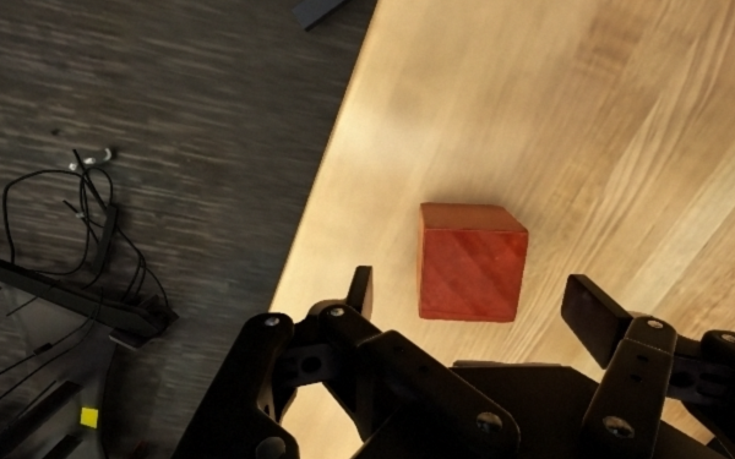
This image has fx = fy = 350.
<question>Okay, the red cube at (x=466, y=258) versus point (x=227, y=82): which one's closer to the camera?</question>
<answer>The red cube at (x=466, y=258)</answer>
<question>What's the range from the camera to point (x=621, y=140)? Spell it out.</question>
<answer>Eighteen centimetres</answer>
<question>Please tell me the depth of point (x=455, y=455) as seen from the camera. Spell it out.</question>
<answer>Six centimetres</answer>
